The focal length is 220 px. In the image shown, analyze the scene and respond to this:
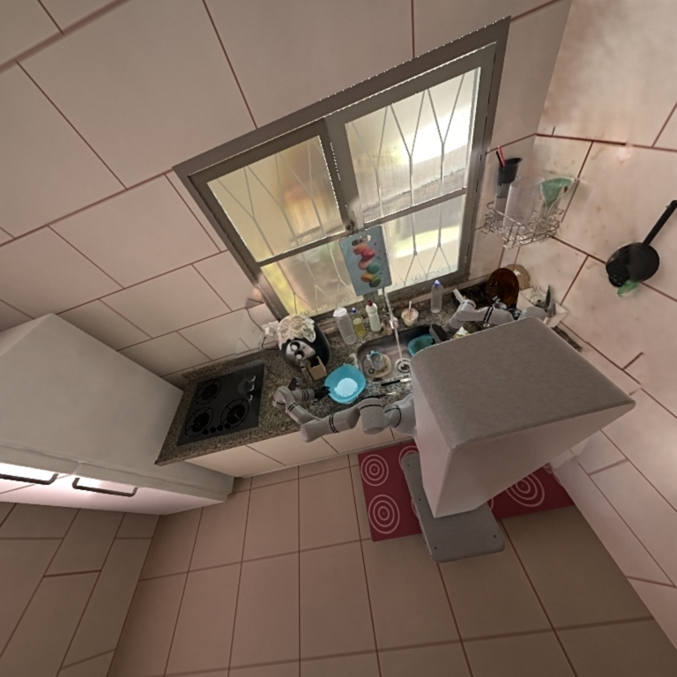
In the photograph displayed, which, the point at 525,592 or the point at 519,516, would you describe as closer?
the point at 525,592

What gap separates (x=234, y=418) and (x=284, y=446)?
0.419 m

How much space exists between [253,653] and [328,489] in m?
0.917

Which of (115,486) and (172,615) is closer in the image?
(115,486)

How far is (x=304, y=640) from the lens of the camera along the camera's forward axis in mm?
1316

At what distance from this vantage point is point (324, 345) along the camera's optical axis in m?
1.348

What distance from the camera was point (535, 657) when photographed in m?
1.077

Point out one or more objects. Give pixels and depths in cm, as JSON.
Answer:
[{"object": "window sash", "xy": [292, 179], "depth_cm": 94.0}, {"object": "green funnel", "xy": [554, 190], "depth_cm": 83.7}, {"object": "brown glass plate", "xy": [508, 289], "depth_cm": 127.0}, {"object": "macaron cutting board", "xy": [372, 256], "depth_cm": 120.0}, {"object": "bowl", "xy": [349, 375], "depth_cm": 131.8}, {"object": "white lace doily", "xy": [293, 323], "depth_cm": 126.4}]

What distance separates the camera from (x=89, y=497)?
1354mm

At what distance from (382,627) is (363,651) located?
0.145 m

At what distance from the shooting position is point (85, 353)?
1.253m

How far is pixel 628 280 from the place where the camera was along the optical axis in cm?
74.7

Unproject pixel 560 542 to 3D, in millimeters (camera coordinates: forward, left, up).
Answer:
(1277, -1259, -1159)

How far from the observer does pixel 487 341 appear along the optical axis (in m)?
0.350

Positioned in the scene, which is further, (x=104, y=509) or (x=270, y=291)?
(x=104, y=509)

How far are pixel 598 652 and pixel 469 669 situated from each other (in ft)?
1.938

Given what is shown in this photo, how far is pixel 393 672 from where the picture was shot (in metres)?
1.162

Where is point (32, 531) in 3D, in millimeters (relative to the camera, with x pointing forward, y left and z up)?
(1346, 1834, -1158)
